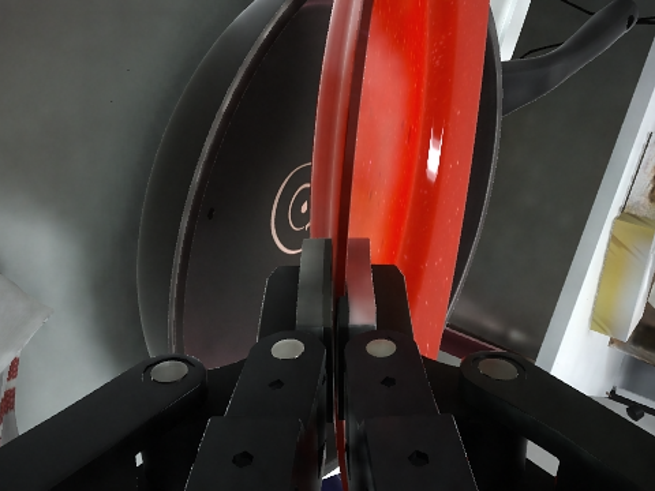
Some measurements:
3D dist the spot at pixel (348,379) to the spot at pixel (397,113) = 6.8 inches
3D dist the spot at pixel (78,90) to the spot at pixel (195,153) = 2.1 inches
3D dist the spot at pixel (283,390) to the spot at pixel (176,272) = 6.8 inches
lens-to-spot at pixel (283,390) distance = 4.2 inches
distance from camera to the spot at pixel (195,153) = 10.8 inches
